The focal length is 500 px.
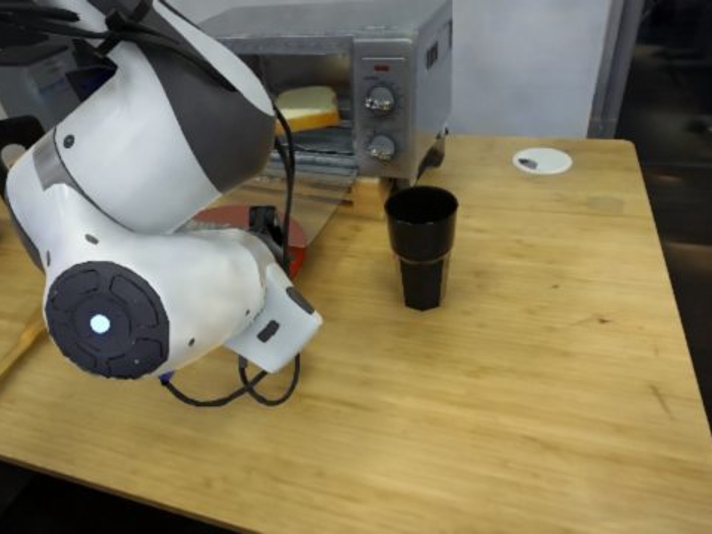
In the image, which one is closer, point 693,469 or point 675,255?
point 693,469

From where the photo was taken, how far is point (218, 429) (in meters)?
0.48

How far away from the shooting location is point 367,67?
0.62m

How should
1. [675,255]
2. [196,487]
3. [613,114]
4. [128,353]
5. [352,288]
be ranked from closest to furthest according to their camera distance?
1. [128,353]
2. [196,487]
3. [352,288]
4. [613,114]
5. [675,255]

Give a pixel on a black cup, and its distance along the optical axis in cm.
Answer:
[422, 289], 55.0 cm

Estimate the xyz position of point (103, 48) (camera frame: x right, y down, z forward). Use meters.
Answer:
(-0.131, -0.113, 0.255)

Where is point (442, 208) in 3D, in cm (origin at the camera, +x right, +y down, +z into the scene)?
(9.5, -6.4, 54.4)

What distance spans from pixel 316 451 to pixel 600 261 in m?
0.41

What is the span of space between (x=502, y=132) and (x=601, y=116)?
0.648ft

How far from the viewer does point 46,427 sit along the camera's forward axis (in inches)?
19.60

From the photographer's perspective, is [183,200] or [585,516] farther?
[585,516]

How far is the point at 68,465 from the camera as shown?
0.46 metres

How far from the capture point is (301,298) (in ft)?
1.37

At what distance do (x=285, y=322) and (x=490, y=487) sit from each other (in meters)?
0.22

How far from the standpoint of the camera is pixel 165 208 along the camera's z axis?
0.30 metres

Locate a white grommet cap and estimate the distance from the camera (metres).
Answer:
(543,162), 0.808 metres

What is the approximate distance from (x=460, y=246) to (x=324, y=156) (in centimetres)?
23.5

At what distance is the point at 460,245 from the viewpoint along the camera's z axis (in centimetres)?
66.5

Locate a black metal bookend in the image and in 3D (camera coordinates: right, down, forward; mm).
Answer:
(31, 131), at (-533, -223, 808)

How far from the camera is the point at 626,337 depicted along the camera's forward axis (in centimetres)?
51.6
